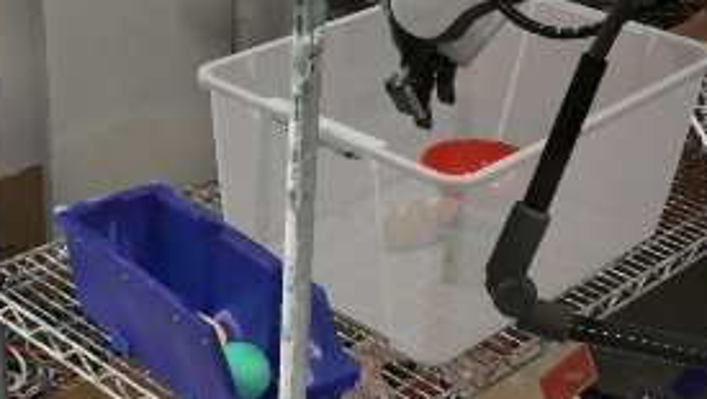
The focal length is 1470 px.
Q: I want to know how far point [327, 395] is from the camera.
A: 4.7 ft.
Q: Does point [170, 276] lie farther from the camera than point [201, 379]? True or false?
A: true
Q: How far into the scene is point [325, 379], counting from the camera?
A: Depth: 4.7 ft.
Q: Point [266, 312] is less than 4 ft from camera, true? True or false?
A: false
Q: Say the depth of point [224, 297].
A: It's 5.2 ft away.
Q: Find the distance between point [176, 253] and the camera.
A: Approximately 5.4 ft.
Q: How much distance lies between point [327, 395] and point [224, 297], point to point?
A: 0.7 ft
